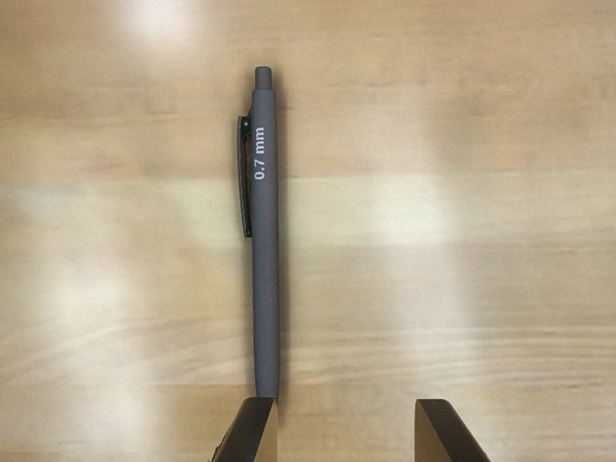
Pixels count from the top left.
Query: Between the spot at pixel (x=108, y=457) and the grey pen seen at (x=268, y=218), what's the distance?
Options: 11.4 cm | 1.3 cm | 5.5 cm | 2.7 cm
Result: 11.4 cm
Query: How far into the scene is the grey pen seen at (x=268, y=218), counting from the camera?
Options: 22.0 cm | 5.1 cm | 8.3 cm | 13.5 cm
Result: 22.0 cm
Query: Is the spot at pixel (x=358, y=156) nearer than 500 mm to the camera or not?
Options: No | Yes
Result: Yes
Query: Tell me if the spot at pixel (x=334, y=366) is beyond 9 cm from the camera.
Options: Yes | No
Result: Yes
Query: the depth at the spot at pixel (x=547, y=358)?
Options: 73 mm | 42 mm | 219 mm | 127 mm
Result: 219 mm
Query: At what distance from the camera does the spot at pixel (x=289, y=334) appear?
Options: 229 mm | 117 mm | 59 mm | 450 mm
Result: 229 mm
